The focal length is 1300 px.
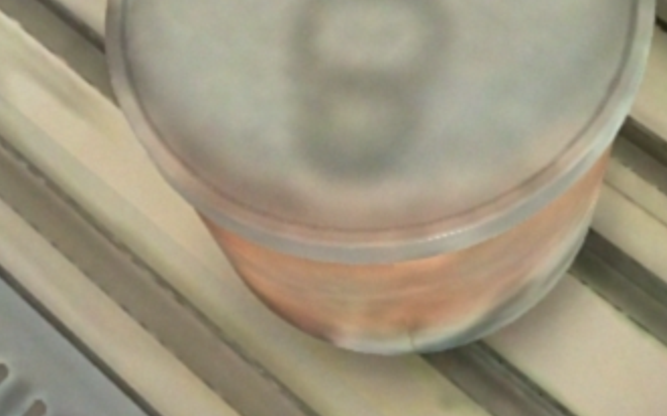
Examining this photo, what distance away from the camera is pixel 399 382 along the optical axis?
0.237 metres

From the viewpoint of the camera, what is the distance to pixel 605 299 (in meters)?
0.239

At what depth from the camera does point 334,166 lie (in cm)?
18.2

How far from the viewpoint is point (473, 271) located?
0.195m

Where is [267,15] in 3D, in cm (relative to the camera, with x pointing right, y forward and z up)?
(-1.0, 19.4, 2.9)

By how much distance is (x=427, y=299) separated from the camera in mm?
201

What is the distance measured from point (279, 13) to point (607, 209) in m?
0.084

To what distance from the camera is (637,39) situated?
182 millimetres

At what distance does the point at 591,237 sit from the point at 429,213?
7.8 centimetres

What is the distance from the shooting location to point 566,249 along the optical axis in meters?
0.218

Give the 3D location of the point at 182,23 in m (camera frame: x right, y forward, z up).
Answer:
(-0.023, 0.195, 0.028)

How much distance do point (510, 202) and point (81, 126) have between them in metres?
0.121

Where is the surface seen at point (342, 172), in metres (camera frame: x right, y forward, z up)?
(0.001, 0.181, 0.005)

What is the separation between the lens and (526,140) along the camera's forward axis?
0.180 m

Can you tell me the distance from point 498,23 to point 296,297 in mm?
55

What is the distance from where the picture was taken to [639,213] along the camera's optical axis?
0.804ft

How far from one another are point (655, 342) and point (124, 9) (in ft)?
0.364
